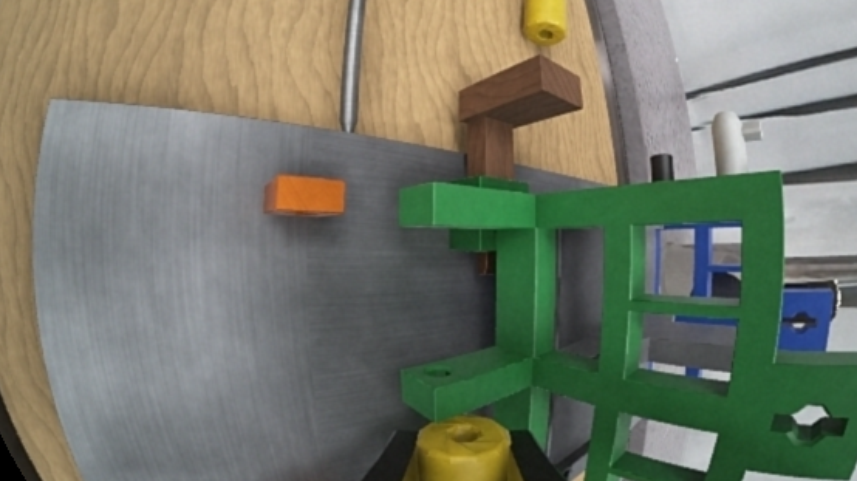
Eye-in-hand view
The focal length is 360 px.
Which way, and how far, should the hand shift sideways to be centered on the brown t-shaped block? right by 1.1 centimetres
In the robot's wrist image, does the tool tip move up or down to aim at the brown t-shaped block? up
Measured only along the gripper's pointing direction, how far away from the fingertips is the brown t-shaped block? 4.6 centimetres
